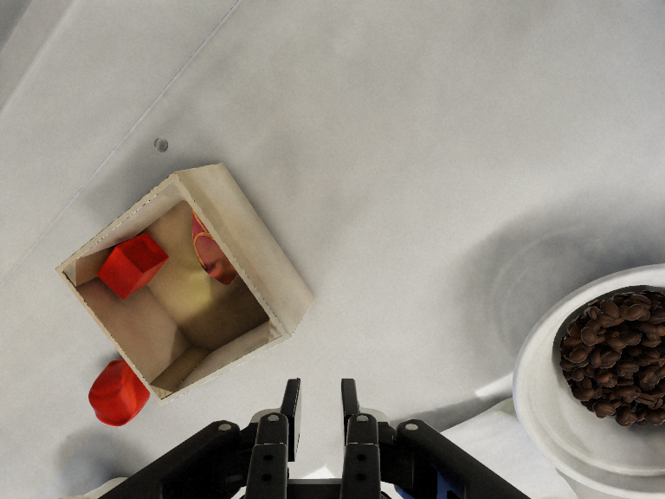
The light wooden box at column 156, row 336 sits 13 inches from the camera.
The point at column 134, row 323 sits 12 inches from the camera.
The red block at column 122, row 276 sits 12 inches from the camera.
